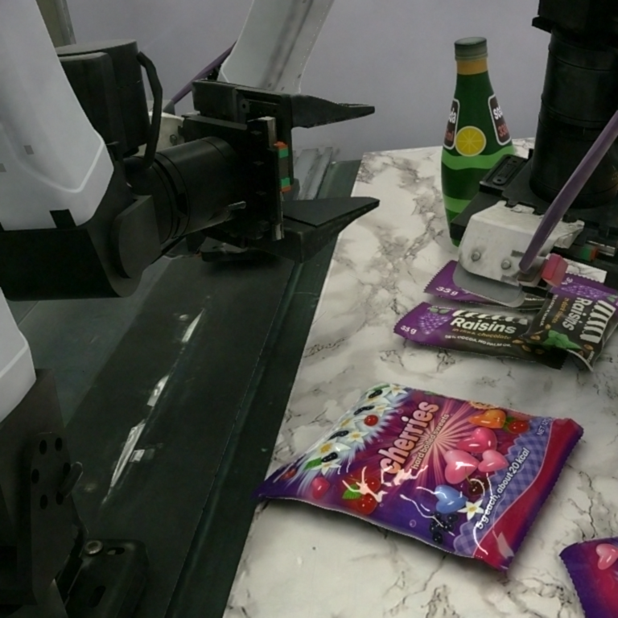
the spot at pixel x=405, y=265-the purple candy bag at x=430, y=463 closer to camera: the purple candy bag at x=430, y=463
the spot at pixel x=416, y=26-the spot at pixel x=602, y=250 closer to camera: the spot at pixel x=602, y=250
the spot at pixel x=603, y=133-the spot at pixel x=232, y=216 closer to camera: the spot at pixel x=603, y=133
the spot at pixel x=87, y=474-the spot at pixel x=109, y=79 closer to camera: the spot at pixel x=109, y=79
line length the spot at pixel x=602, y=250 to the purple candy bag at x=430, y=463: 0.171 metres
